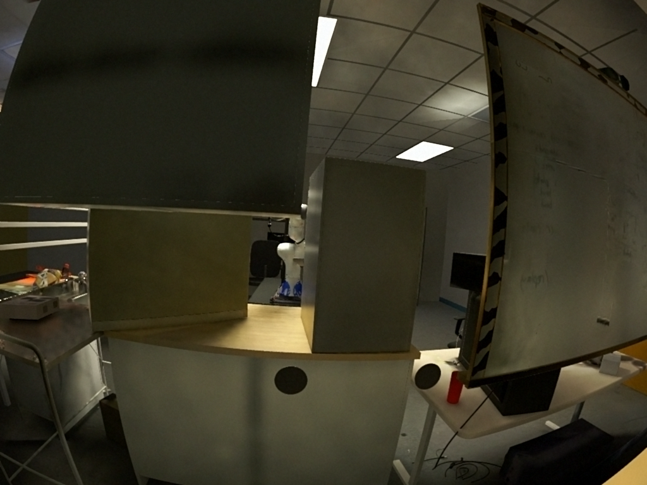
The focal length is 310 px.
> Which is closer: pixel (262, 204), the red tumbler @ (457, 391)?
pixel (262, 204)
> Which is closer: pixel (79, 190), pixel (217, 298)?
pixel (79, 190)
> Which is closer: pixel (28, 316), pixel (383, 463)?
pixel (28, 316)
